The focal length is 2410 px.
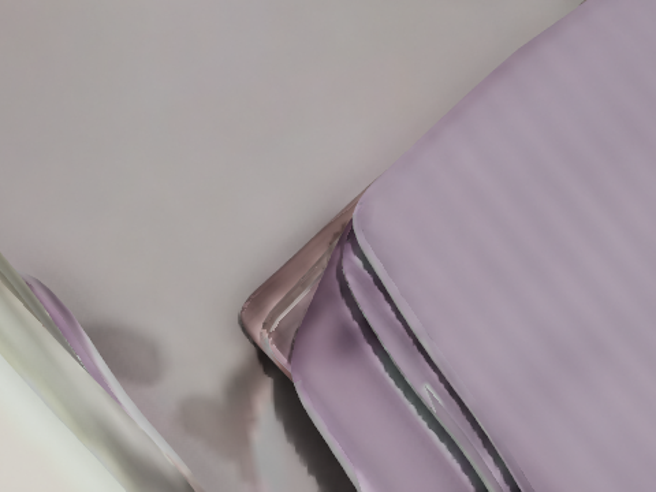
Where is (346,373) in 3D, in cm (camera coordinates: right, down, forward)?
(0.4, 2.6, 49.2)

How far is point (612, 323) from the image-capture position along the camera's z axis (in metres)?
0.471

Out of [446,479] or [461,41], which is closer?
[446,479]

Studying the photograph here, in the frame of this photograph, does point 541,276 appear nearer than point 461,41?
Yes

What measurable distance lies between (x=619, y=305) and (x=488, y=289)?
0.085 feet

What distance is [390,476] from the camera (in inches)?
19.11

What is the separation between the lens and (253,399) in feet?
1.730

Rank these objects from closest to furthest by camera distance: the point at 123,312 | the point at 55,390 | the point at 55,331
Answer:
the point at 55,390, the point at 55,331, the point at 123,312

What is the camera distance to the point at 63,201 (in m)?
0.535

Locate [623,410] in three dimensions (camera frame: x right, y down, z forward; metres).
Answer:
(0.057, 0.032, 0.465)

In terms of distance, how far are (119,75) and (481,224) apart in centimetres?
10.5

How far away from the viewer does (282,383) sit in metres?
0.528

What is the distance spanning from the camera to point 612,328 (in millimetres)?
471

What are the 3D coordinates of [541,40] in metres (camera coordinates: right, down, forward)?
(0.044, -0.042, 0.496)

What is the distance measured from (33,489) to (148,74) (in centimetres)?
15.3

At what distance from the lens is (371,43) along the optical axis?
1.785ft

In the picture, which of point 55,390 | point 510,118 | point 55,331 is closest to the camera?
point 55,390

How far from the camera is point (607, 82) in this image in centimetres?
48.9

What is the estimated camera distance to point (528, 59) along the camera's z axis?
494 mm

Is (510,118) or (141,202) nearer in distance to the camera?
(510,118)

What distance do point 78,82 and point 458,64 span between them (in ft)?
0.281

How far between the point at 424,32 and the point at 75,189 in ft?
0.283
